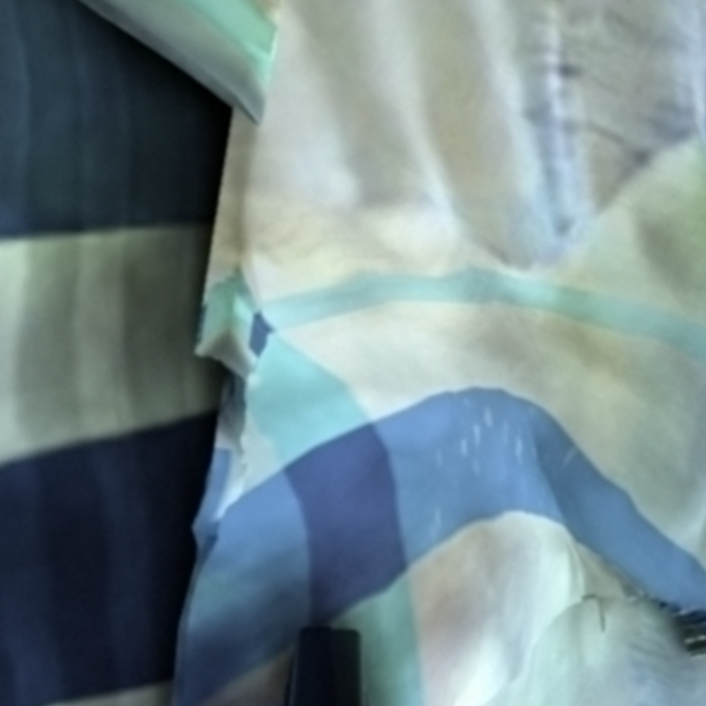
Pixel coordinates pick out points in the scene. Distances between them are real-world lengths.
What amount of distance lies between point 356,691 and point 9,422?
65 millimetres

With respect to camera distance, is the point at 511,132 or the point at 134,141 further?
the point at 511,132

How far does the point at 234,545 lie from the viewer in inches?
3.77

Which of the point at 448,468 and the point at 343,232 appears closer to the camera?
the point at 343,232

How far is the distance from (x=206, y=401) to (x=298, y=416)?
0.058ft

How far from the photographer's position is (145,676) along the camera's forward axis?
4.20 inches

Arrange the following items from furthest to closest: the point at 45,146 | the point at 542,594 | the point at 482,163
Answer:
the point at 542,594 → the point at 482,163 → the point at 45,146

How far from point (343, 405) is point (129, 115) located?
56mm

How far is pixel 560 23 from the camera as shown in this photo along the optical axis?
10.3 cm

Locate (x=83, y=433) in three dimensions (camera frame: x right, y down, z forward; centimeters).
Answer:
(-4.4, 1.3, 8.8)

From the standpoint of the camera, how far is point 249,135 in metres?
0.08

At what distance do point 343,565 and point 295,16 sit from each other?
0.311 ft

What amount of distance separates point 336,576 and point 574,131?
0.325 feet

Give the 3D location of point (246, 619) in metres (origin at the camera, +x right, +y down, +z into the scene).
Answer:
(-0.020, 0.049, 0.099)

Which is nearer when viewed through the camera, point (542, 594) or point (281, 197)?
point (281, 197)

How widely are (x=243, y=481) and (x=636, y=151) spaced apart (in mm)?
103

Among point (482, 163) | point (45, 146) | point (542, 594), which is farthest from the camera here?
point (542, 594)

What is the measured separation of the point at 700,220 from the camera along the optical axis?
12.1 centimetres

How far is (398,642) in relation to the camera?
0.340 feet

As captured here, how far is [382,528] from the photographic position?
108 mm

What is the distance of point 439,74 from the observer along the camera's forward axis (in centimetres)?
9.3

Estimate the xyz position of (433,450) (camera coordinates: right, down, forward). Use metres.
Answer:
(0.016, 0.019, 0.109)

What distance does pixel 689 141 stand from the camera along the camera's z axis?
122 millimetres
